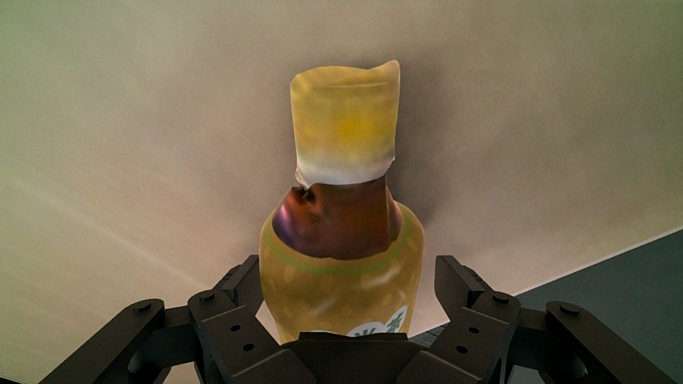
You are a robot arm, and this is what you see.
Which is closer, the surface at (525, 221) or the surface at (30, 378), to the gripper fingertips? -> the surface at (525, 221)
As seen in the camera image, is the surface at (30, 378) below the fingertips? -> yes
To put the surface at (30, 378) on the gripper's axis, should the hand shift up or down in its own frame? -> down
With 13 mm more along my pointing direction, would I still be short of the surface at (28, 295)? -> yes
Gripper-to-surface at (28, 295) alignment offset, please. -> left: 219 mm; down: 37 mm
